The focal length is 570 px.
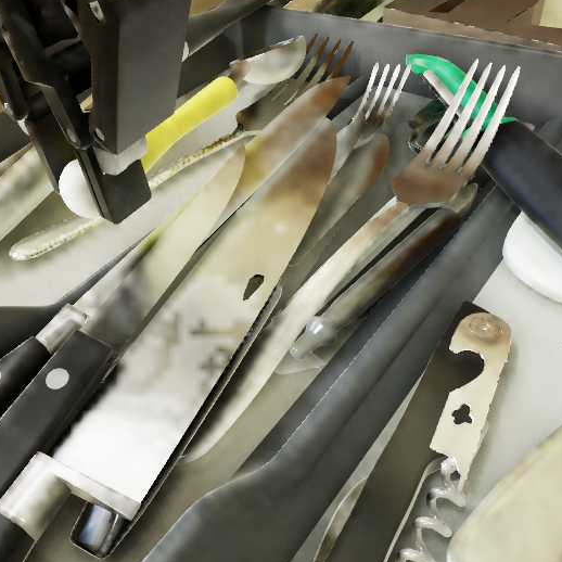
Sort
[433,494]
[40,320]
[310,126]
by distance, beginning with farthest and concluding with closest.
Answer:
[310,126], [40,320], [433,494]

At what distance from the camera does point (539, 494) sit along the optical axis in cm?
16.2

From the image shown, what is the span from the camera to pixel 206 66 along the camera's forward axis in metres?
0.368

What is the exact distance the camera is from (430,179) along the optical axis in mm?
245

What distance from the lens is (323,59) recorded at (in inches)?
13.58

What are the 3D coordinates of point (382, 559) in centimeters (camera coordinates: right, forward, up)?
(2.4, 14.7, -6.8)

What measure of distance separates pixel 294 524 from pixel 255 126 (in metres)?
0.218

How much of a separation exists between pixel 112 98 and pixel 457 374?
0.435 ft

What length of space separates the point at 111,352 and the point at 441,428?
10.5cm

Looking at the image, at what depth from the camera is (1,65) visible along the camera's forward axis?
0.189m

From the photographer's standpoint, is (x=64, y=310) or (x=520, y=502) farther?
(x=64, y=310)

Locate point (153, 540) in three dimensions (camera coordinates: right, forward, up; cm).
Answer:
(-3.6, 16.1, -7.2)

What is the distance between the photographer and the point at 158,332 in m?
0.196

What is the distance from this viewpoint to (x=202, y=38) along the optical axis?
319 mm

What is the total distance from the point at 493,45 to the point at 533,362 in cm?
17.4

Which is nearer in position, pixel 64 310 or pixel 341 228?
pixel 64 310

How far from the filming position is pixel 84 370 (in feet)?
0.592
